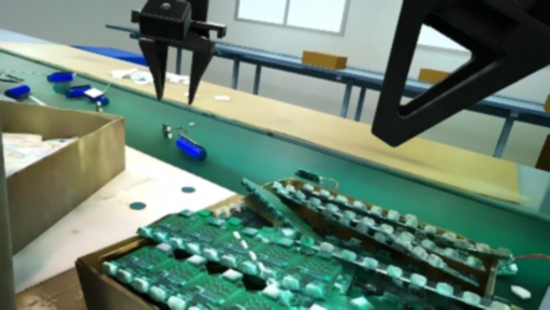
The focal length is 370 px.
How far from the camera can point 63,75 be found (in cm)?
105.0

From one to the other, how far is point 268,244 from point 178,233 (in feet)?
0.202

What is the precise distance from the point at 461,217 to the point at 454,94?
0.469 meters

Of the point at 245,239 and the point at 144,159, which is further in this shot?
the point at 144,159

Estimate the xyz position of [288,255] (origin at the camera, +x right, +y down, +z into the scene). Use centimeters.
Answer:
(0.8, 6.2, 23.0)

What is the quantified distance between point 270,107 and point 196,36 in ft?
2.206

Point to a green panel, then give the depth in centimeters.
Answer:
(192, 237), 24.7 centimeters

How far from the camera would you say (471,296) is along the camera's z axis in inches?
7.76

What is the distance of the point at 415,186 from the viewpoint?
668mm

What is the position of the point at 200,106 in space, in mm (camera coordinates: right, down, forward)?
(-194, -127, 966)

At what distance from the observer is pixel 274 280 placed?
20.4 centimetres

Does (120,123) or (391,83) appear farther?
(120,123)

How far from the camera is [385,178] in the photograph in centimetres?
68.8

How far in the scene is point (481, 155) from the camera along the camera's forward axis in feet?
2.994

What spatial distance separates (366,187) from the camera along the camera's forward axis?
627mm

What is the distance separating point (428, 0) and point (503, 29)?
3.1cm

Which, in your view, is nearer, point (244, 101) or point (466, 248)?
point (466, 248)

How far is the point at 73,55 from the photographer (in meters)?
1.494
